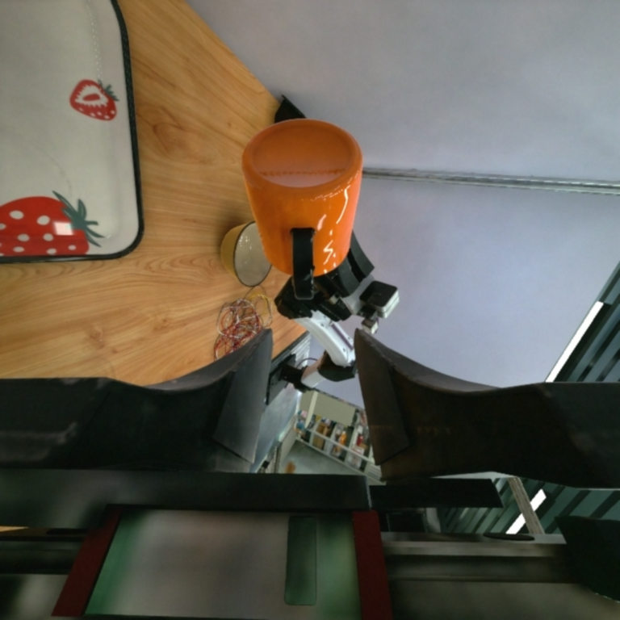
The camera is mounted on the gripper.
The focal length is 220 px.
proximity winner the point at (576, 206) vs the orange mug @ (303, 199): the orange mug @ (303, 199)
the point at (557, 243) vs the point at (468, 28) closest: the point at (468, 28)
straight-line distance the point at (578, 123) to the orange mug @ (303, 199): 61.3 centimetres
the point at (261, 115) depth beyond the point at (337, 307): 6.6 centimetres
front-most of the point at (562, 53), the point at (578, 123): the point at (562, 53)
the point at (562, 53) to the point at (468, 28) straight line: 12.6 centimetres
the point at (557, 243) to the point at (261, 115) straight line: 93.8 centimetres
